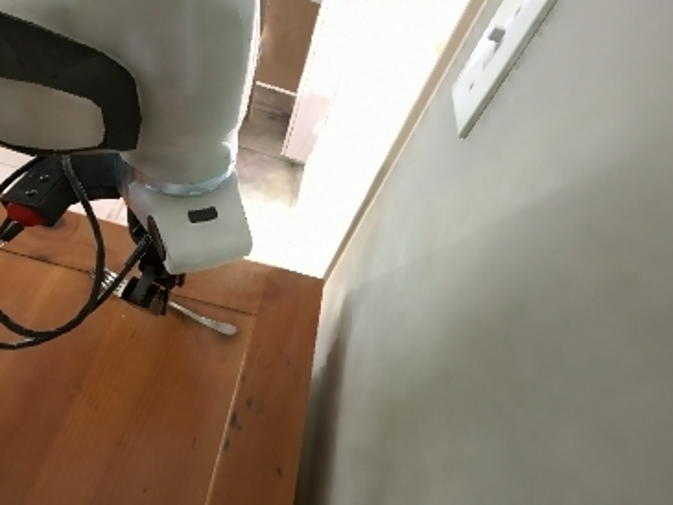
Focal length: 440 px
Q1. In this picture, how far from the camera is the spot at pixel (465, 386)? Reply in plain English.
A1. The spot at pixel (465, 386) sits about 275 mm away.

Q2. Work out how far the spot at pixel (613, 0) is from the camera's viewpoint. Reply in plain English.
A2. It's roughly 246 mm from the lens.

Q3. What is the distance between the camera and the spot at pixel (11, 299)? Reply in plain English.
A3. Estimated at 452 mm.

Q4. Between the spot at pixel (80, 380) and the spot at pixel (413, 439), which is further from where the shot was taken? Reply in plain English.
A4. I think the spot at pixel (80, 380).

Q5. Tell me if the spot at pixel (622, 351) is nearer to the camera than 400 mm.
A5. yes

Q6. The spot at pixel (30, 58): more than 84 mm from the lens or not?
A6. yes

